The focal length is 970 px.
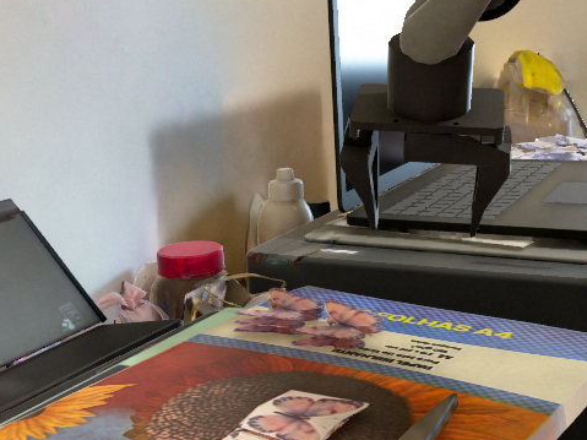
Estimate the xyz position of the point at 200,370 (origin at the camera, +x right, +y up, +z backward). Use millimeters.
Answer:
(-52, -85, -547)

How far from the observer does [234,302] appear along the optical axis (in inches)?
32.96

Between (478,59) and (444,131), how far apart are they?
3.666 feet

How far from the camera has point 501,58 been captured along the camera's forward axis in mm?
1731

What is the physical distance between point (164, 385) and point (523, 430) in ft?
0.627

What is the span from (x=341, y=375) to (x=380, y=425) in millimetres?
67

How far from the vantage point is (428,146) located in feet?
2.145

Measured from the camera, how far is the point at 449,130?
0.645 meters

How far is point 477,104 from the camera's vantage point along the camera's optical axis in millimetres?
671

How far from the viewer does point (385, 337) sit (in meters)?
0.587

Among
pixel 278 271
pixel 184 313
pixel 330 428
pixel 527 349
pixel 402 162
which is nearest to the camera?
pixel 330 428

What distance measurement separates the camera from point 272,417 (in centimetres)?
47.0

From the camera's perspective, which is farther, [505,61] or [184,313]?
[505,61]

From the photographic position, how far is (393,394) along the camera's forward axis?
0.504 metres

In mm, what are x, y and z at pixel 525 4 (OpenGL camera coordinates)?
(408, 380, -1724)

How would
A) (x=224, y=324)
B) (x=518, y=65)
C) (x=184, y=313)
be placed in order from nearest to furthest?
1. (x=224, y=324)
2. (x=184, y=313)
3. (x=518, y=65)

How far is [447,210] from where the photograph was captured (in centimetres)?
92.7

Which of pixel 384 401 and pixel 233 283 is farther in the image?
pixel 233 283

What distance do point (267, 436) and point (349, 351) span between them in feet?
0.408

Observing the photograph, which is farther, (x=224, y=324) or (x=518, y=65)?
(x=518, y=65)

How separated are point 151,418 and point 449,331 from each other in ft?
0.653

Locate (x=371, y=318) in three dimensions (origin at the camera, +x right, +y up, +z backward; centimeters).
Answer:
(4.8, -6.0, -59.6)
